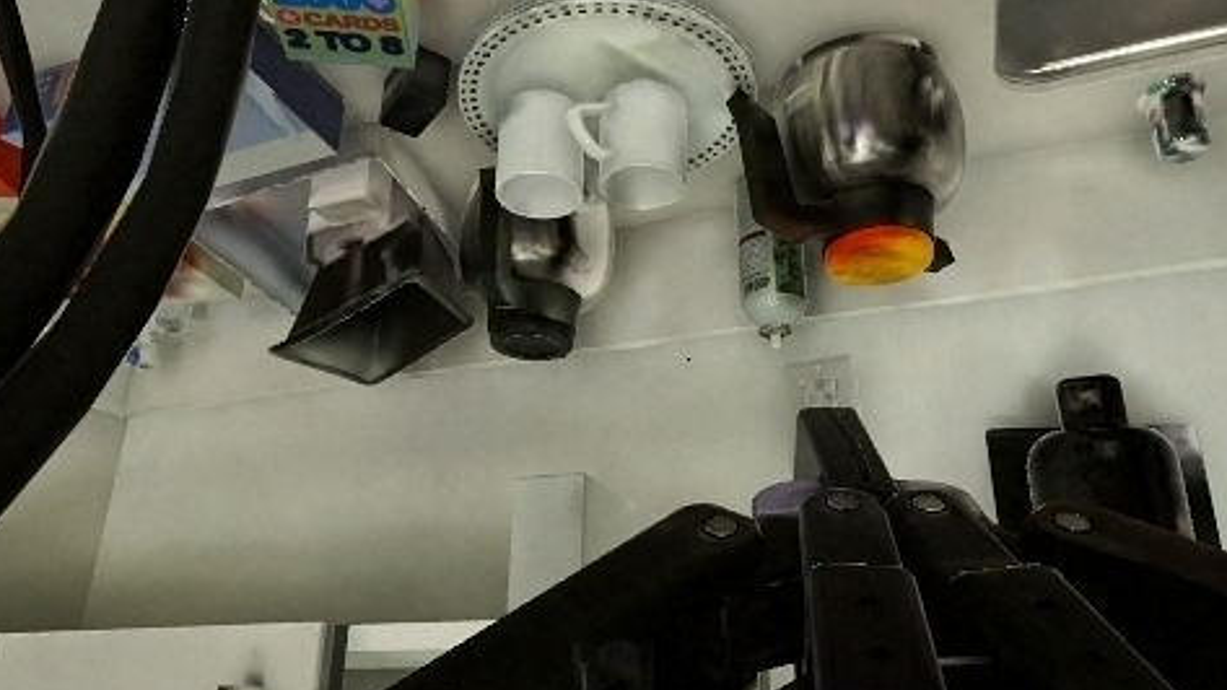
Question: For this image, determine the depth of the white mug at (647, 172).
Answer: About 31.4 inches from the camera.

Question: Okay, the black container at (359, 299) versus the coffee carafe at (852, 172): which one's closer to the camera?
Answer: Pretty sure it's the coffee carafe.

Question: Does the black container at (359, 299) measure wider than 16 inches across? (Y/N)
Answer: N

Question: Not the length, the width: how wide is the white mug at (647, 172)?
Answer: Somewhere near 3.4 inches.

